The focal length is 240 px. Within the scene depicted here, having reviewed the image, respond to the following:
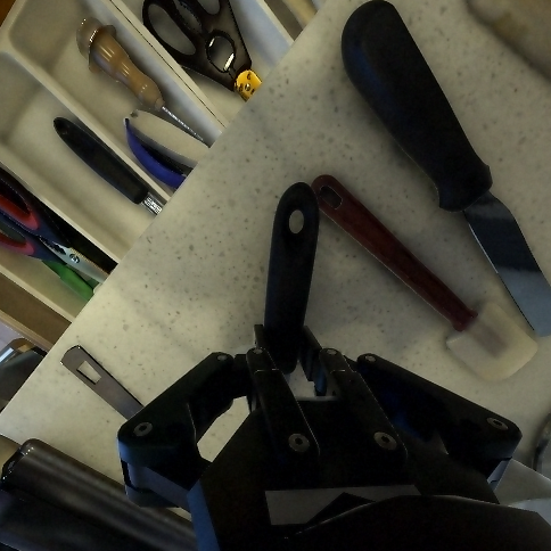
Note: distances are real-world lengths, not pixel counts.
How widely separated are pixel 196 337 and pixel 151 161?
19.6cm

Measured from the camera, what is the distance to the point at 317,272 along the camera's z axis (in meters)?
0.18

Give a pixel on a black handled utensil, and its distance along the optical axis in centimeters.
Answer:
(461, 182), 17.5 centimeters

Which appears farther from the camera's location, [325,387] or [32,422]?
[32,422]

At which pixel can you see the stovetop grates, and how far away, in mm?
[46, 535], 132 mm

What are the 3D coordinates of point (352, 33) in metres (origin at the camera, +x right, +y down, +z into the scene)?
(0.037, -0.124, 0.151)

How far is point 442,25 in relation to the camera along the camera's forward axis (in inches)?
6.93

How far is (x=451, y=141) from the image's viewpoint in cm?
16.9

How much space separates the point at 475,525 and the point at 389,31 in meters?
0.20

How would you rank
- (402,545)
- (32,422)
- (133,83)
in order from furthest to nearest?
(133,83) > (32,422) > (402,545)

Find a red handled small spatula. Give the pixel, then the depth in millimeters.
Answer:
[487,340], 207 millimeters

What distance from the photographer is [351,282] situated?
0.625ft

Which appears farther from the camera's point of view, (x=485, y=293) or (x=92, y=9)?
(x=92, y=9)

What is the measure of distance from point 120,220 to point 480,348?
0.40 m

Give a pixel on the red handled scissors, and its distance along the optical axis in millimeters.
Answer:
(51, 245), 260 millimeters

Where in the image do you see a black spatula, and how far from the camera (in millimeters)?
(287, 320), 147 millimeters

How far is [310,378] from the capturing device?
13.4 centimetres

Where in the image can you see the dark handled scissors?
(227, 79)

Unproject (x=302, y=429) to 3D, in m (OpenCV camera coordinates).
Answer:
(0.007, 0.048, 0.067)

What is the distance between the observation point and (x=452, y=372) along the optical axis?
0.22 m

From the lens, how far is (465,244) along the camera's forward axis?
0.20 meters

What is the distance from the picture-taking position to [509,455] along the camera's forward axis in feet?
0.26

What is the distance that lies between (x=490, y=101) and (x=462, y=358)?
18.2cm
